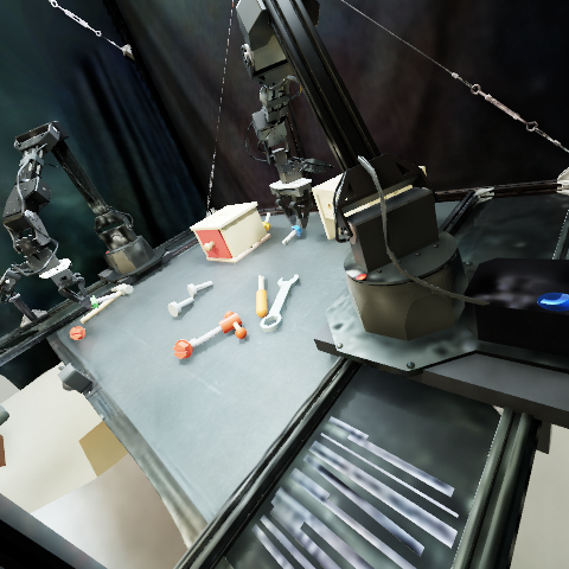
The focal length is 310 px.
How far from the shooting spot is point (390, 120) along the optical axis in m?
0.700

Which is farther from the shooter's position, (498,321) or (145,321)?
(145,321)

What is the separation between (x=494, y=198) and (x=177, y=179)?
1.100 metres

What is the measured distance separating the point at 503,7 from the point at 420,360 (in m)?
0.592

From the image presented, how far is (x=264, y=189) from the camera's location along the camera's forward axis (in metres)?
1.094

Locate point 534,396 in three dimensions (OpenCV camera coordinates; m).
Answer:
(0.200, 0.090, 0.249)

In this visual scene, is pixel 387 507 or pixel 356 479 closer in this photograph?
pixel 387 507

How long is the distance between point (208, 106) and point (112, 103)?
34.0 cm

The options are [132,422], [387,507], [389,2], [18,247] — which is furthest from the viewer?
[18,247]

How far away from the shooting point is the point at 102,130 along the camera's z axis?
1072 millimetres

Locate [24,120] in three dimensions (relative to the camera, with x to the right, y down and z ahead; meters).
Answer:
(-0.783, -0.494, 0.940)

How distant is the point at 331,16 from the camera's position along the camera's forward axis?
65.8 centimetres

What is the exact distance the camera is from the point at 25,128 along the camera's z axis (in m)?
0.947

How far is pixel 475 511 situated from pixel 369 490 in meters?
0.081

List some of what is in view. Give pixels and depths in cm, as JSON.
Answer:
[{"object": "wooden box", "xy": [247, 228], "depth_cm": 85.8}, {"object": "light grey wrench", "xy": [285, 289], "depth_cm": 59.6}]

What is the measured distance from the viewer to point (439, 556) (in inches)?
8.58

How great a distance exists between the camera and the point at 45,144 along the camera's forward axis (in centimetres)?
77.2

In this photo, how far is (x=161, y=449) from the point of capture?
1.255ft
